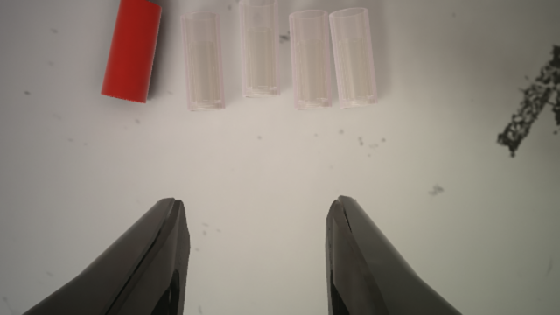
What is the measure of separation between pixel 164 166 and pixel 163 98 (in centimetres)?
2.8

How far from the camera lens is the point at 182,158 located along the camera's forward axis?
0.219 meters

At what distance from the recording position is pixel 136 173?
21.9cm

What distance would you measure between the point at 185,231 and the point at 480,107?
0.155 metres

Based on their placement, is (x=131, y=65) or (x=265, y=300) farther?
(x=265, y=300)

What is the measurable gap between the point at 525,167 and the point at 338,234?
0.163 metres

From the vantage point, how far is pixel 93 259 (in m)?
0.220

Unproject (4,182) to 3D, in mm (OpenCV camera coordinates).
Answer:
(-112, 10, 219)

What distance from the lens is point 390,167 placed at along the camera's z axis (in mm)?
219

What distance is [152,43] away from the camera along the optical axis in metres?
0.206

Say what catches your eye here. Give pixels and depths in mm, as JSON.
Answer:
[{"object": "red pen cap", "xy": [138, 38], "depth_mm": 201}, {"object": "clear pen cap", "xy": [305, 39], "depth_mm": 202}]

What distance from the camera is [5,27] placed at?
0.712 feet

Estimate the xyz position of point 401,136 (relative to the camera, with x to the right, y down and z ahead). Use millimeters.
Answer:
(49, -8, 219)

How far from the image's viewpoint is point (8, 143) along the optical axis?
219 millimetres

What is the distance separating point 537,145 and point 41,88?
0.202 meters

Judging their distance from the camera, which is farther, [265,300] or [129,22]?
[265,300]

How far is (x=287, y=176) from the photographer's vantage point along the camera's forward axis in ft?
0.719
